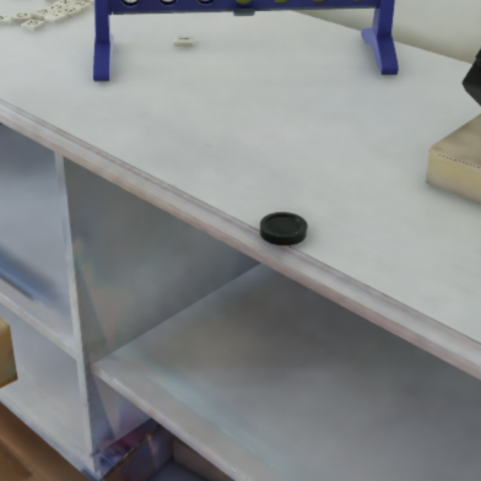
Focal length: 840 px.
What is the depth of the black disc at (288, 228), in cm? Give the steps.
True size ≈ 3.2 cm
Edges: (260, 228), (307, 228)
Size in pixels = 307 - 260 = 47 px
Depth = focal length × true size / size in pixels = 840 × 3.2 / 47 = 57.2 cm
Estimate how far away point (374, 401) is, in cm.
87.6
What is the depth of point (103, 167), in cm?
67.3
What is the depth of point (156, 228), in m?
0.90
